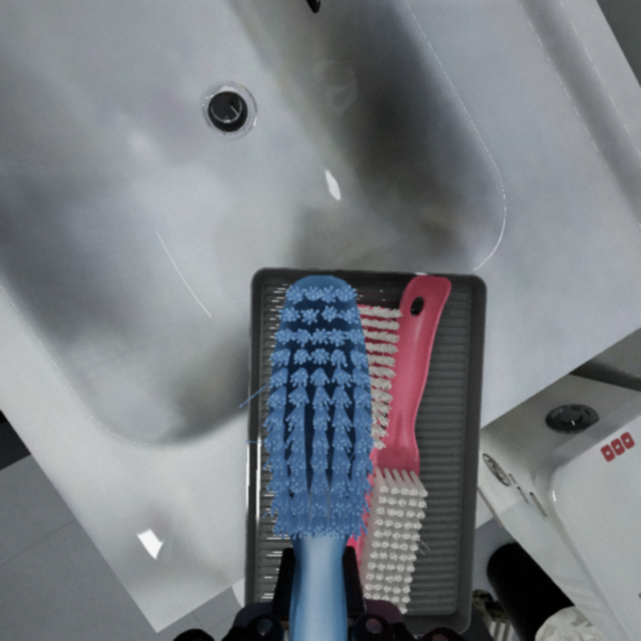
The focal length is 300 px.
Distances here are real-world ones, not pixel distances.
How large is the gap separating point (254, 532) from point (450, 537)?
0.487 ft

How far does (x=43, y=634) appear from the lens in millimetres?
1041

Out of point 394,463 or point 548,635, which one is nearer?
point 394,463

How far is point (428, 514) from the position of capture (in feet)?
0.737

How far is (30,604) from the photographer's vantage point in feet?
3.394

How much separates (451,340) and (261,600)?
0.240 m

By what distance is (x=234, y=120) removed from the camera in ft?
1.138

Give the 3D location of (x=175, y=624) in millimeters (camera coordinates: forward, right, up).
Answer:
(1062, -519, -1089)

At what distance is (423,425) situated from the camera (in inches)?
8.70

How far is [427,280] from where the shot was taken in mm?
190

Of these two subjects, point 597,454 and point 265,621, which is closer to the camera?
point 265,621

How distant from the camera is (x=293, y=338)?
4.06 inches

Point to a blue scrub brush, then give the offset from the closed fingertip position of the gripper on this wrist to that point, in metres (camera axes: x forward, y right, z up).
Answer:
[326, 348], offset (-0.010, 0.003, 0.099)

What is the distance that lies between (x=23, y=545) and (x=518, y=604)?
1654 mm

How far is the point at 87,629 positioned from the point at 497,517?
144.0 cm

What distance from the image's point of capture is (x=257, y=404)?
0.709ft

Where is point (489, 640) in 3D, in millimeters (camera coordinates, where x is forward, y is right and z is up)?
(629, 358, -679)

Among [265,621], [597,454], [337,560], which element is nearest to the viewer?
[265,621]
